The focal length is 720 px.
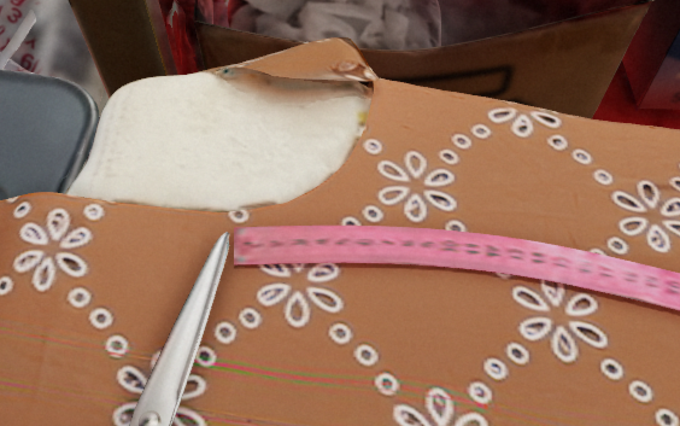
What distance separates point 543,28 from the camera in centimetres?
60.2

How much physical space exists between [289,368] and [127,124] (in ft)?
0.46

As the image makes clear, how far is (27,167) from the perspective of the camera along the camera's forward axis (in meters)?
0.33

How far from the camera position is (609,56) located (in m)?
0.66

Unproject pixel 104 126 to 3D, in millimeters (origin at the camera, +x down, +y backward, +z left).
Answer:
(-41, -334, 112)

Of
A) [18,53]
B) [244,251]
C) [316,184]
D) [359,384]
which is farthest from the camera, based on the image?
[18,53]

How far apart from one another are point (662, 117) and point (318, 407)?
84.5cm

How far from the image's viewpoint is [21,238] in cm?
29.8

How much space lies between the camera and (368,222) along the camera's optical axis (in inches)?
12.36

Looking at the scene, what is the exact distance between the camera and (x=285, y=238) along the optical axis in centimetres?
30.4

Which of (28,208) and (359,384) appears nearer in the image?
(359,384)

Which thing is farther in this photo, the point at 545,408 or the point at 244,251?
the point at 244,251

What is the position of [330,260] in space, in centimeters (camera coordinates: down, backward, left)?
(2.0, -30.0, 0.4)

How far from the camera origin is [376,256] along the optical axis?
11.93 inches

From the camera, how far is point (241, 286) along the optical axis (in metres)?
0.29

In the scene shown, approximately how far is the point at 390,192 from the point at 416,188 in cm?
1.2

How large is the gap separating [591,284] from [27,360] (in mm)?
227
